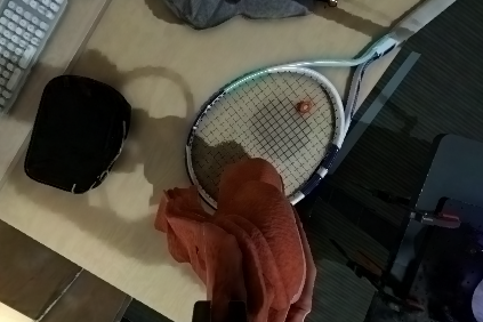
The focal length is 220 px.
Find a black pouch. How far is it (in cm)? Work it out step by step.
Pixel: (74, 150)
Edge pixels: (63, 190), (94, 80)
Apparent span = √((94 - 63)² + (190 - 80)²) = 114 px
Real span ≈ 22.4 cm
Distance from the camera = focal length × real span / apparent span = 220 × 22.4 / 114 = 43.2 cm
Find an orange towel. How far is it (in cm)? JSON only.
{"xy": [251, 215], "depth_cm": 14.6}
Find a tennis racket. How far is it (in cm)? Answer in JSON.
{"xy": [423, 15], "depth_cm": 41.5}
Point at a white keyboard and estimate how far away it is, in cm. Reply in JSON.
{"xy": [15, 11], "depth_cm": 42.3}
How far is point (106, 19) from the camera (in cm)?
44.5
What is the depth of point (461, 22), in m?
1.155
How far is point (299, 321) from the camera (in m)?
0.106
